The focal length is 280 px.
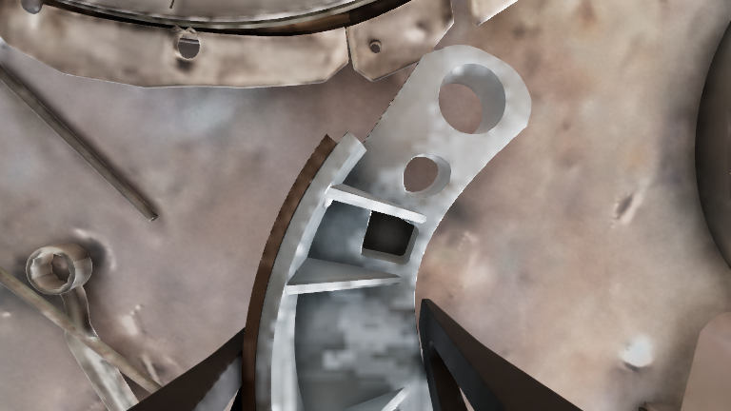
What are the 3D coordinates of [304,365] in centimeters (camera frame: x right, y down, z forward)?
(-2.1, 5.6, 9.8)

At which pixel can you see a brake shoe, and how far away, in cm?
[325, 340], 9.7 cm

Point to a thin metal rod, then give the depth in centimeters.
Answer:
[82, 149], 14.5 centimeters

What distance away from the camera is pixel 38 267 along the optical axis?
0.486ft

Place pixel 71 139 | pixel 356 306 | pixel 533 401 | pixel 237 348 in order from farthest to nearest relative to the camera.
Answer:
pixel 71 139 > pixel 356 306 > pixel 237 348 > pixel 533 401

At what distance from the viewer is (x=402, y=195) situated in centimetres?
9.3

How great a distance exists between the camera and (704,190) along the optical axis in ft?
0.507

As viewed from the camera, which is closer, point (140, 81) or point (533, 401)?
point (533, 401)

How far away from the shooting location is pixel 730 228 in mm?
143

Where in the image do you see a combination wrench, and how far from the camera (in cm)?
(80, 307), 14.9 cm

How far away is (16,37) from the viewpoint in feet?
0.311

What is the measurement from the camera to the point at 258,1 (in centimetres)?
8.5

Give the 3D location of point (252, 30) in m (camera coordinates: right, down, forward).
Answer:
(-0.043, -0.066, 0.107)

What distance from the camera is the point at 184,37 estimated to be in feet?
0.351

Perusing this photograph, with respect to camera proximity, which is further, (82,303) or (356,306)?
(82,303)

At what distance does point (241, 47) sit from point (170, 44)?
0.024m

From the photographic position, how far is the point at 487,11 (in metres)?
0.101

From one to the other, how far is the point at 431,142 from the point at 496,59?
33mm

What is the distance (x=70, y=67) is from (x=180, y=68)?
1.45 inches

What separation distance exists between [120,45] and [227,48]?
0.117 ft
